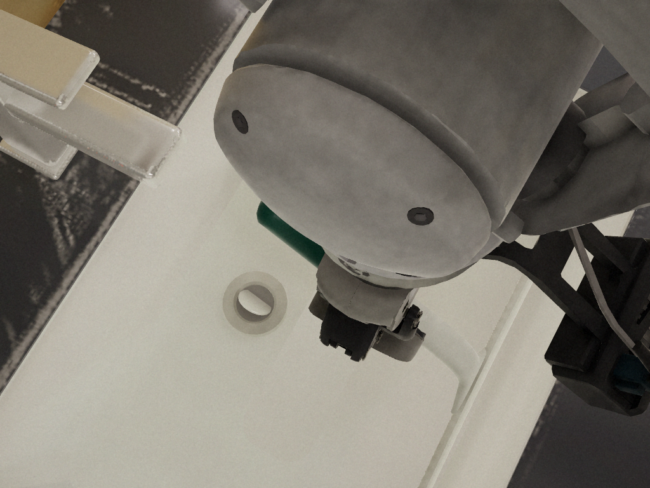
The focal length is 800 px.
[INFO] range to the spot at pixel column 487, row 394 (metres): 0.63
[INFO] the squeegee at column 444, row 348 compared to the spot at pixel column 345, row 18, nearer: spot at pixel column 345, row 18
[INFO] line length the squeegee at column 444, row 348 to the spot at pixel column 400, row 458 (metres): 0.21
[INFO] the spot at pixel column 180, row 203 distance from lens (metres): 0.61
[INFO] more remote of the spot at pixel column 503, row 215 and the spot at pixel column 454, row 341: spot at pixel column 454, row 341
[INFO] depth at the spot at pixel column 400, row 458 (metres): 0.64
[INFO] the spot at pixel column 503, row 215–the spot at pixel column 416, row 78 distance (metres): 0.04
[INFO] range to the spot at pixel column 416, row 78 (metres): 0.16
